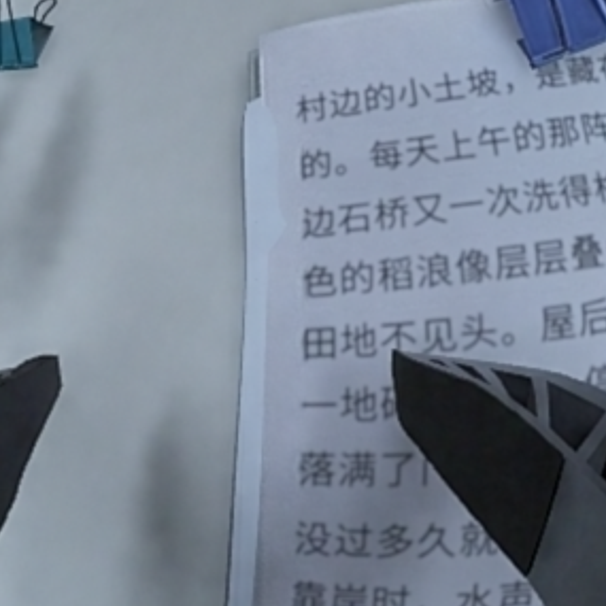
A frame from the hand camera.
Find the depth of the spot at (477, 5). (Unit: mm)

167

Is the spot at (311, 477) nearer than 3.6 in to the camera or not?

no

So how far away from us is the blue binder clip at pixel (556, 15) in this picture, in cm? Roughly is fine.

15

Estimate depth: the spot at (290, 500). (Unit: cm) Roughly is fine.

16

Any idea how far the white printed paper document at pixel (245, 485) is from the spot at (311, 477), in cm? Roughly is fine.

2

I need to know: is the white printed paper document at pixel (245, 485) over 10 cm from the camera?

yes

